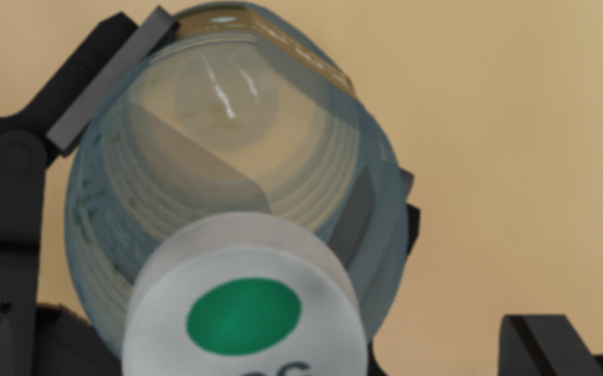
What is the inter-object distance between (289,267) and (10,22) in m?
0.23

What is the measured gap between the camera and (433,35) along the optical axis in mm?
377

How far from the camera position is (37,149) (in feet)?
0.85

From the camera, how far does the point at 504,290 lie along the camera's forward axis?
1.303ft

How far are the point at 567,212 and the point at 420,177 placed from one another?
0.05 metres

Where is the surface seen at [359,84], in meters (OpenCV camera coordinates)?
(0.017, -0.031, 0.379)

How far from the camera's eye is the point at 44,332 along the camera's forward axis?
10.22 inches

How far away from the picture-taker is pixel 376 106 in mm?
381

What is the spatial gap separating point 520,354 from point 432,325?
0.854 ft

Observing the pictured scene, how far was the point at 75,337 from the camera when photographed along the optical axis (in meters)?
0.26

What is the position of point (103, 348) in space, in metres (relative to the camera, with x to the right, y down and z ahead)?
(-0.041, 0.034, 0.263)

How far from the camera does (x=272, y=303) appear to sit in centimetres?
16.0

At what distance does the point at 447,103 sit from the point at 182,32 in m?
0.13

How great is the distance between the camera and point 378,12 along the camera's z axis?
0.37m

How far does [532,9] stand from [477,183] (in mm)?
55

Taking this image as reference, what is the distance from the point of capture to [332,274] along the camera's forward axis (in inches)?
6.40

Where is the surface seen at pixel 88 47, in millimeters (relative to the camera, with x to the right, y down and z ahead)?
(-45, -30, 266)
